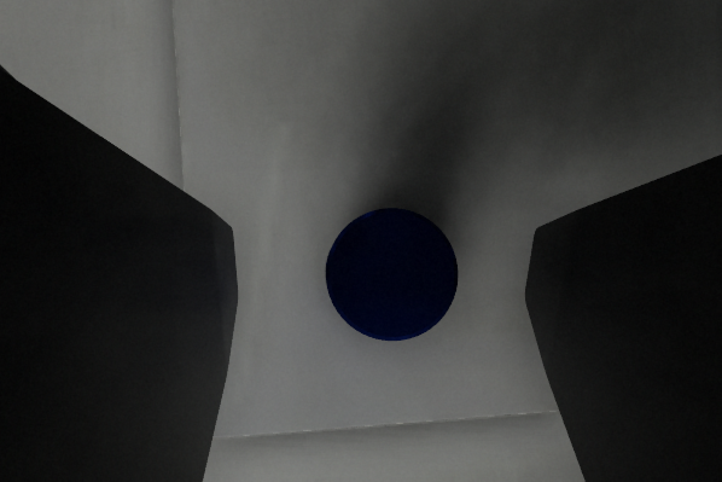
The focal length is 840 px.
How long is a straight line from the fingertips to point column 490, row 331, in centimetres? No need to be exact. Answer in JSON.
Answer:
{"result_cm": 3}
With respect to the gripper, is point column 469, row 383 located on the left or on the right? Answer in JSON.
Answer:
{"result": "right"}
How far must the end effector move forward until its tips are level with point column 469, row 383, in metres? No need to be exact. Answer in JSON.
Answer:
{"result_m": 0.01}
